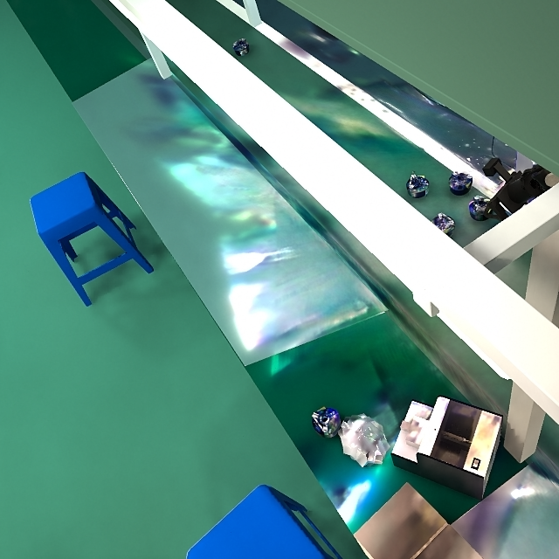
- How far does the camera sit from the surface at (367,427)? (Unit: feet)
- 4.2 feet
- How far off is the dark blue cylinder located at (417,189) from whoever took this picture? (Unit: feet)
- 5.4 feet
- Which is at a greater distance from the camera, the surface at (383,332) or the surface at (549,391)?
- The surface at (383,332)
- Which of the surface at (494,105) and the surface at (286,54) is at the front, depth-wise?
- The surface at (494,105)
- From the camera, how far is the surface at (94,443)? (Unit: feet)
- 7.6 feet
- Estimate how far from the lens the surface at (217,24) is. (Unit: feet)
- 8.5 feet
